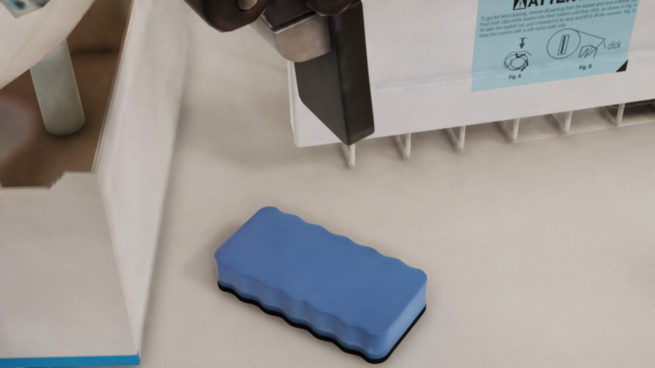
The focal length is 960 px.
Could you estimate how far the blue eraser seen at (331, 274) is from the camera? approximately 0.497m
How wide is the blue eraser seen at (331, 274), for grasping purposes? approximately 0.056m
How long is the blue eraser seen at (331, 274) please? approximately 0.110m
